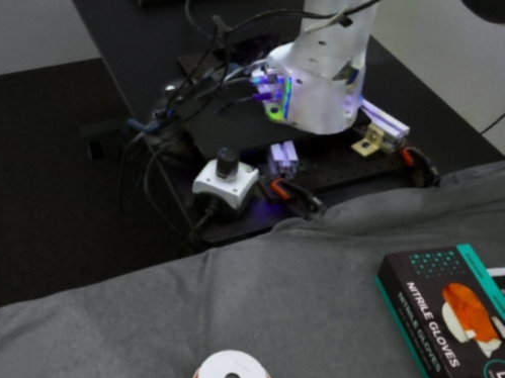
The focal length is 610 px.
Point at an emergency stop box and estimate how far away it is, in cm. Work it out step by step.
Position in the image: (217, 189)
Edge pixels: (203, 168), (248, 202)
Apparent size = √((248 - 203)² + (202 - 168)²) = 56 px
Physical size ≈ 9.3 cm
Depth = focal length · physical size / apparent size = 610 · 9.3 / 56 = 101.3 cm
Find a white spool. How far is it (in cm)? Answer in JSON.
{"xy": [217, 370], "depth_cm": 73.4}
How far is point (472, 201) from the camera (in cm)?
102.8
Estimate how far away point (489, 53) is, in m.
1.62
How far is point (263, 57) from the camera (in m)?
1.18
